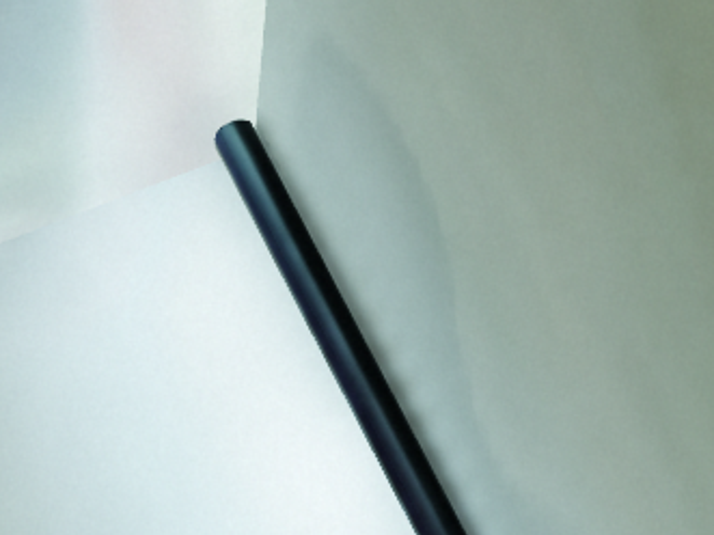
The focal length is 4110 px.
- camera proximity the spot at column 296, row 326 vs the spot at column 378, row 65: the spot at column 378, row 65
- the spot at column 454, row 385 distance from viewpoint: 1129 mm
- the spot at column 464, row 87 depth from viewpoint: 1002 mm
